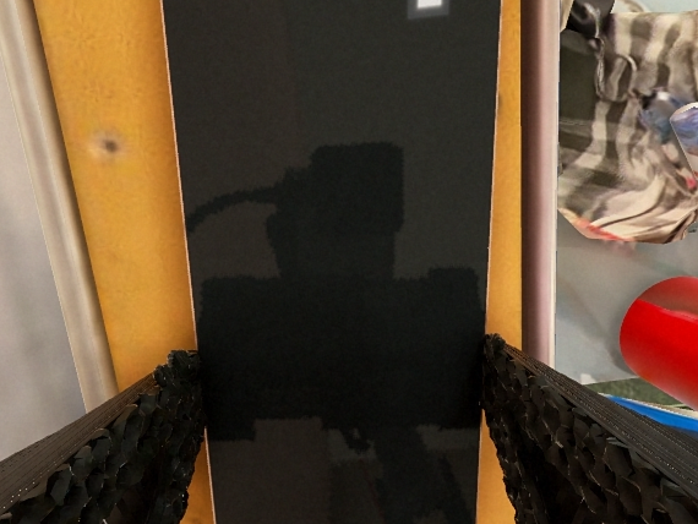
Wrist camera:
Give the depth of the spot at (632,482) relative to the camera. [millimetres] Spell it out. Forty-eight millimetres
How far from the smartphone @ (320,349) is the spot at (272,208)? [millimetres] Spell it out. Thirty-six millimetres
From the viewpoint of this shot, is the smartphone @ (320,349) under 60 millimetres away? No
What's the camera's distance to the spot at (483,81)? [millimetres] Spell it out. Eighty-four millimetres
If I'm looking through this camera, how far away is the spot at (350,93)? [millimetres] Spell it out. Eighty-three millimetres
